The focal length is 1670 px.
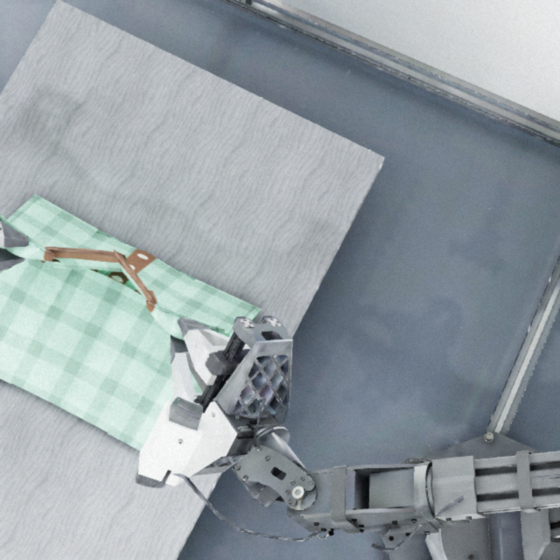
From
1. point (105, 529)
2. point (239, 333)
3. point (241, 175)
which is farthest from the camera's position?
point (241, 175)

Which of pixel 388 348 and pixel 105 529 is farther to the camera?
pixel 388 348

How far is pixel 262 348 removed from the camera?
4.501 feet

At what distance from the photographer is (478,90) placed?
1.777 metres

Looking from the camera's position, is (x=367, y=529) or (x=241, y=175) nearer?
(x=367, y=529)

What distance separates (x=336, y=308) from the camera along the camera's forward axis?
5.667ft

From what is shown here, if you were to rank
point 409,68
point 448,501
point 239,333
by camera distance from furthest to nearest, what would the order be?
point 409,68 → point 239,333 → point 448,501

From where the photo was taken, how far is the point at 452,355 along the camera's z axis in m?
1.717

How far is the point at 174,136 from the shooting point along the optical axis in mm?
1684

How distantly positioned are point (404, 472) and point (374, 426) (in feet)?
1.247

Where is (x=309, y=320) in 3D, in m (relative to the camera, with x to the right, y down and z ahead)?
(0.030, 0.042, 1.723)

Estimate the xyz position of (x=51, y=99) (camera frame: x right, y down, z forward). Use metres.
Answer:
(-0.231, -0.183, 1.691)

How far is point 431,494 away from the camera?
129.3cm

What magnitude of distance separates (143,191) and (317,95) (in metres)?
0.242

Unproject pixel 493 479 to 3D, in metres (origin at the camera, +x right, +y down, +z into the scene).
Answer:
(0.163, 0.153, 1.284)

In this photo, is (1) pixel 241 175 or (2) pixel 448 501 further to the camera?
(1) pixel 241 175

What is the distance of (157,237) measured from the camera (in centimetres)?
165.4

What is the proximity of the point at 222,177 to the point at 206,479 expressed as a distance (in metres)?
0.305

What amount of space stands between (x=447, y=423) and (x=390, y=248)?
193 mm

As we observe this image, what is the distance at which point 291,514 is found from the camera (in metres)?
1.330

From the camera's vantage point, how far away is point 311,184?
1674mm

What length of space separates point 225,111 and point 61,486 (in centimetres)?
41.1
